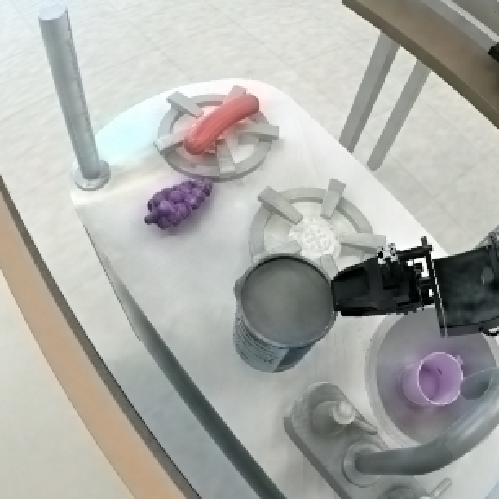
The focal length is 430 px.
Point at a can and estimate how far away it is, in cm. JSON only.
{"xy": [292, 320], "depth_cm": 26.9}
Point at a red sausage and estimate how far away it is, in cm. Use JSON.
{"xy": [201, 132], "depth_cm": 42.1}
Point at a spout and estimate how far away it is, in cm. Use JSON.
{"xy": [481, 416], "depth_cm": 20.8}
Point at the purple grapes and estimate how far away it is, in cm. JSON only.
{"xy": [163, 212], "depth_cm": 38.6}
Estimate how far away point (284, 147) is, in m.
0.48
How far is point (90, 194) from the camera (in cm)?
42.5
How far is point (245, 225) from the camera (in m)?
0.43
